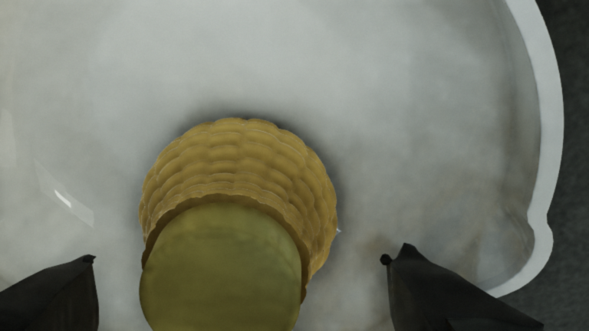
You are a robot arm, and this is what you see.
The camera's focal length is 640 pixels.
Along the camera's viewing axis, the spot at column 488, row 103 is 110 millimetres out.
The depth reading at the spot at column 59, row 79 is 122 millimetres.
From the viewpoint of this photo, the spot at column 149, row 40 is 120 millimetres away.
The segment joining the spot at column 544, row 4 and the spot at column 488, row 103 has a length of 26 millimetres.
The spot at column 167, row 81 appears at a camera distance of 124 millimetres.
